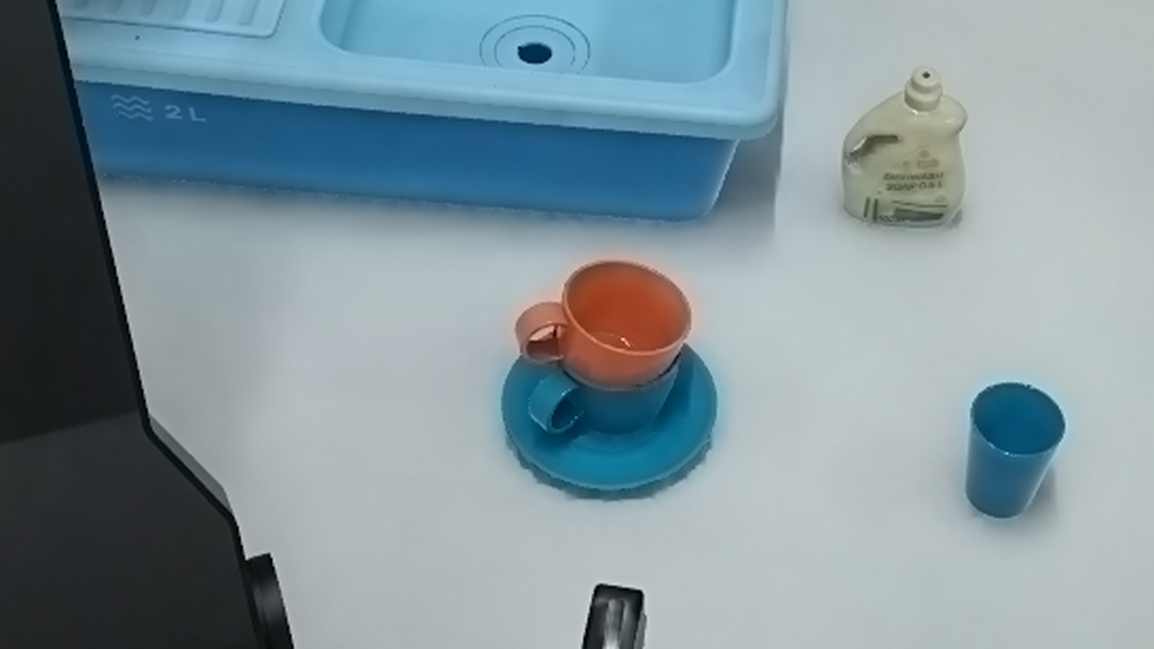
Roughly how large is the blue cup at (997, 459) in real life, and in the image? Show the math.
True size ~ 6.2 cm
Endpoints: (974, 507), (1034, 387)
Size in pixels = sqrt((1034 - 974)**2 + (507 - 387)**2) = 134 px
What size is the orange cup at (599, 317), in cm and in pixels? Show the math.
True size ~ 6.0 cm
Endpoints: (550, 302), (682, 344)
Size in pixels = sqrt((682 - 550)**2 + (344 - 302)**2) = 139 px
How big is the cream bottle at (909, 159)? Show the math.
True size ~ 6.2 cm
Endpoints: (841, 157), (965, 161)
Size in pixels = sqrt((965 - 841)**2 + (161 - 157)**2) = 124 px
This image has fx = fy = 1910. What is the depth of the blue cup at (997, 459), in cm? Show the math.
Depth = focal length * true size / size in pixels = 1910 * 6.2 / 134 = 88.4 cm
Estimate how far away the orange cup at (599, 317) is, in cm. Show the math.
Depth = focal length * true size / size in pixels = 1910 * 6.0 / 139 = 82.4 cm
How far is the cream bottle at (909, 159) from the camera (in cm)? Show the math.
Depth = focal length * true size / size in pixels = 1910 * 6.2 / 124 = 95.5 cm
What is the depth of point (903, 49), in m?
1.084
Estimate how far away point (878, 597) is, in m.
0.823
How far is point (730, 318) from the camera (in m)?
0.931
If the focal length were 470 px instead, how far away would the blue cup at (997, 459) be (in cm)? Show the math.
Depth = focal length * true size / size in pixels = 470 * 6.2 / 134 = 21.7 cm
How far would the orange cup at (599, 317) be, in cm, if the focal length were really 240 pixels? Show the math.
Depth = focal length * true size / size in pixels = 240 * 6.0 / 139 = 10.4 cm
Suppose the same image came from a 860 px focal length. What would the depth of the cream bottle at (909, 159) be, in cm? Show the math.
Depth = focal length * true size / size in pixels = 860 * 6.2 / 124 = 43.0 cm
